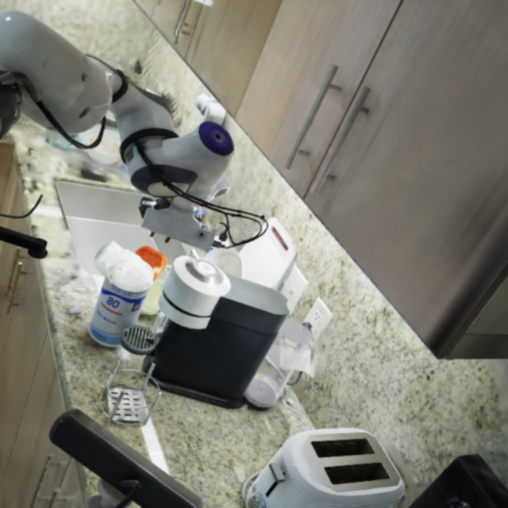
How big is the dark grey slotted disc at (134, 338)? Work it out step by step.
Physical span ≈ 9.0 cm
Edges: (120, 334), (157, 346)
Apparent span = √((157 - 120)² + (346 - 334)²) = 39 px
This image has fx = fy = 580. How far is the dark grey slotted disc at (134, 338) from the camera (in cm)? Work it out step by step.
Depth = focal length · physical span / apparent span = 580 · 9.0 / 39 = 133.8 cm
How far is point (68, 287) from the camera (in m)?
1.560
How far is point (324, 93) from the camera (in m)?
1.034
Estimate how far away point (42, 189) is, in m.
1.924
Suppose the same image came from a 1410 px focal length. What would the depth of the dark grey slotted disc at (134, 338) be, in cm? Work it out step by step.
Depth = focal length · physical span / apparent span = 1410 · 9.0 / 39 = 325.4 cm
